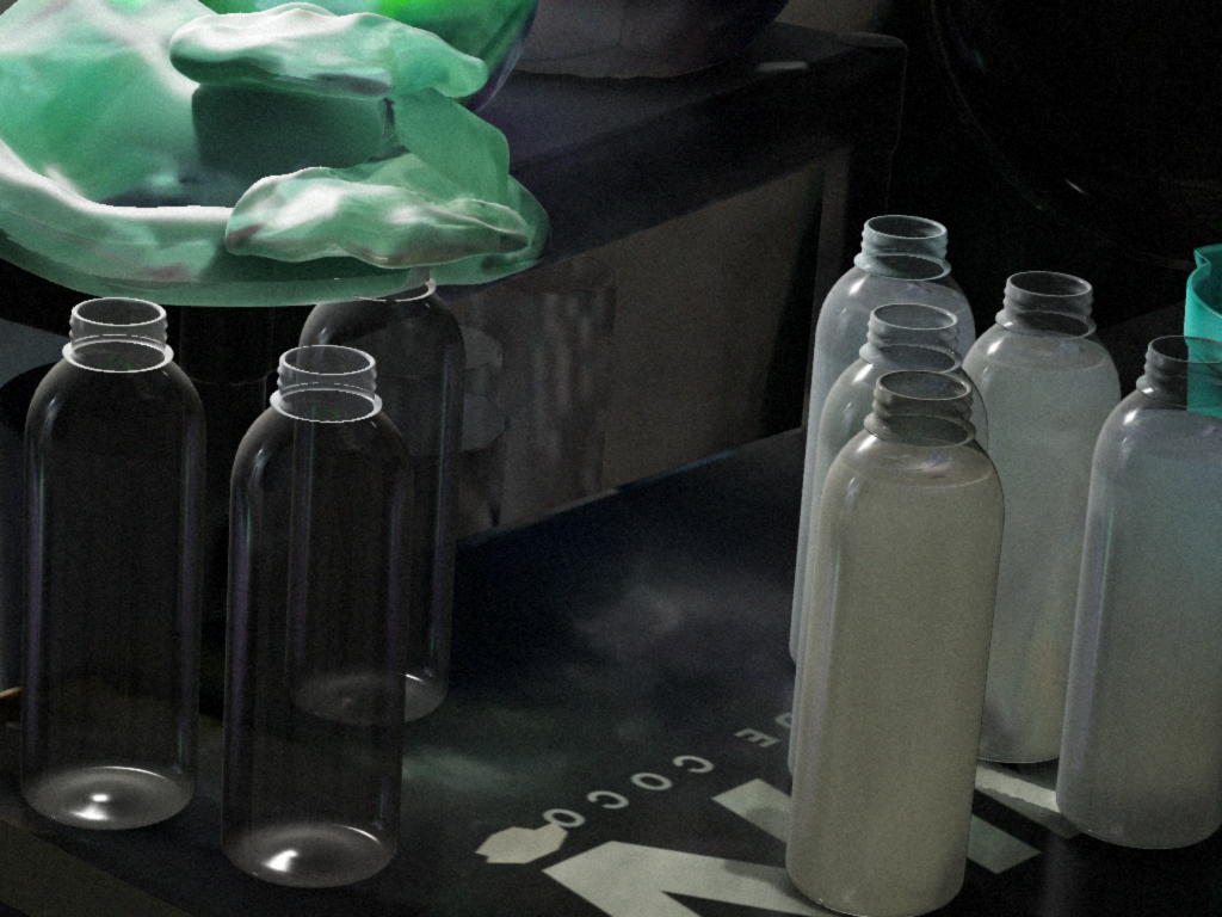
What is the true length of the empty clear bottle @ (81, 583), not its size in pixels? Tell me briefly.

Somewhere around 20 centimeters.

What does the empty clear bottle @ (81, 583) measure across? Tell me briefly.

Maybe 7 centimeters.

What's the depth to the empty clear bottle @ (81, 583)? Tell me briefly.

146 centimeters from the camera.

